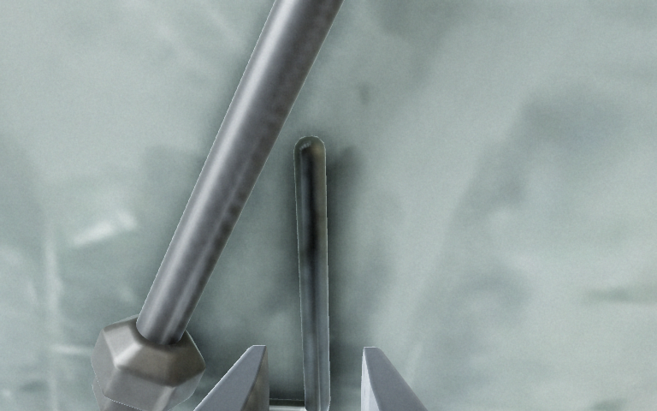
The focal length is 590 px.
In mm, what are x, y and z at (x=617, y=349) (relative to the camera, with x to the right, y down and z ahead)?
(62, 31, 127)

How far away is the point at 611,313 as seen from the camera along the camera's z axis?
12.3 centimetres

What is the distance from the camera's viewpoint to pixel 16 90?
102 mm

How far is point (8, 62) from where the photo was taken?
100mm

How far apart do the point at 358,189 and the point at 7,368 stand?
0.088 m

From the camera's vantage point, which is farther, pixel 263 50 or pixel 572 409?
pixel 572 409

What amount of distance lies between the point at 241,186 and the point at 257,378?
0.031m

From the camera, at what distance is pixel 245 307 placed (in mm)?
123

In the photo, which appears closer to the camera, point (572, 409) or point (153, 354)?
point (153, 354)

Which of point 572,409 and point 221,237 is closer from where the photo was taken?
point 221,237

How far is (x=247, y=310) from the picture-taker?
123mm

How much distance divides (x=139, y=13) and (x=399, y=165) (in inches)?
2.02

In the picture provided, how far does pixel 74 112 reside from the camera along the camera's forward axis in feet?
0.342

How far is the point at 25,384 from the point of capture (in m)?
0.133

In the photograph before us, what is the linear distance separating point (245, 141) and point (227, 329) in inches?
1.96

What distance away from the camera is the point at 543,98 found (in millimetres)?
103

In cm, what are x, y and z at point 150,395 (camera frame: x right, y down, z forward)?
(-3.3, 3.5, 11.0)
